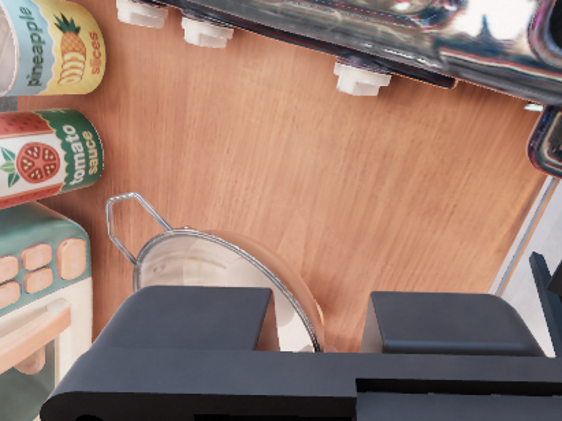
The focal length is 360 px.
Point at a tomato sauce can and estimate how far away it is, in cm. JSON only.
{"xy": [15, 166], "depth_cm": 22.8}
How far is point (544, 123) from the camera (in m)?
0.13
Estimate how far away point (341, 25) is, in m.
0.14
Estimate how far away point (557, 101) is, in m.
0.12
